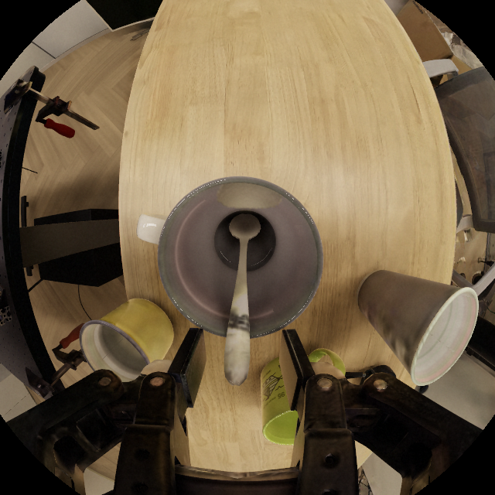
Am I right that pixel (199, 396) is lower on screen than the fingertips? Yes.
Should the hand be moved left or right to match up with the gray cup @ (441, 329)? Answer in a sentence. Relative to the end effector, the gray cup @ (441, 329) falls on the right.
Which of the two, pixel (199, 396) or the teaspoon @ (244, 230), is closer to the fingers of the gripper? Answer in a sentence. Considering pixel (199, 396) and the teaspoon @ (244, 230), the one nearest the gripper tips turns out to be the teaspoon @ (244, 230).
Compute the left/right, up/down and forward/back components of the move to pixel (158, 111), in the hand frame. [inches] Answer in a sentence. Along the gripper's own axes, pixel (158, 111) is offset from the fingertips by 4.4 in left, 8.2 in up and 5.3 in forward.
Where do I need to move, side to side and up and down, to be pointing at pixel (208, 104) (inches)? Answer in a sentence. The horizontal and vertical correction to target pixel (208, 104) is 1.8 in left and 8.2 in up.
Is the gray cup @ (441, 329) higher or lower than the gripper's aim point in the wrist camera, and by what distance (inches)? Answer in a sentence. In the tool frame, the gray cup @ (441, 329)'s up/down displacement from the approach line is 1.6 in down.
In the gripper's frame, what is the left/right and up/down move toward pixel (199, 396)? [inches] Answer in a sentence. The sideways and vertical offset from the gripper's axis to pixel (199, 396) is 2.8 in left and 7.9 in down.
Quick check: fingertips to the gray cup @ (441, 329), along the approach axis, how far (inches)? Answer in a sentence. Projected onto the approach axis, the distance from the fingertips to the gray cup @ (441, 329) comes to 1.2 in.
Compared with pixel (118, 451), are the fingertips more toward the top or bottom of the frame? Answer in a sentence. The fingertips are nearer the top of the frame than pixel (118, 451).
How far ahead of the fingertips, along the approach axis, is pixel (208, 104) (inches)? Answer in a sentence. The remaining forward travel before the fingers are even with pixel (208, 104) is 5.2 in.
